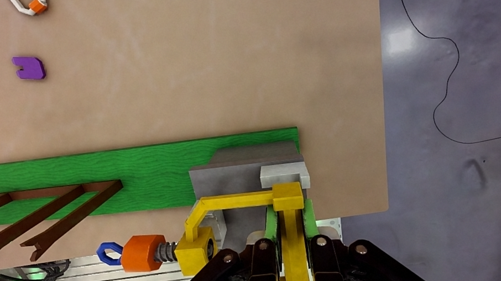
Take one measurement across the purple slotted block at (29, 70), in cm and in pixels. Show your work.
True size ≈ 2.7 cm
Edge pixels: (29, 57), (29, 78)
Size in pixels = 78 - 57 = 21 px
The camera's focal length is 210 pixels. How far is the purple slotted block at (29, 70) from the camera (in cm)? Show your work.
Distance = focal length × true size / size in pixels = 210 × 2.7 / 21 = 27.0 cm
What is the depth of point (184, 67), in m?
0.260
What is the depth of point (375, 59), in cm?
25.2
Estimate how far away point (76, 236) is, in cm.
35.7
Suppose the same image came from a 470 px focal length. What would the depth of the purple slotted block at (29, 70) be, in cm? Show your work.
Distance = focal length × true size / size in pixels = 470 × 2.7 / 21 = 60.4 cm
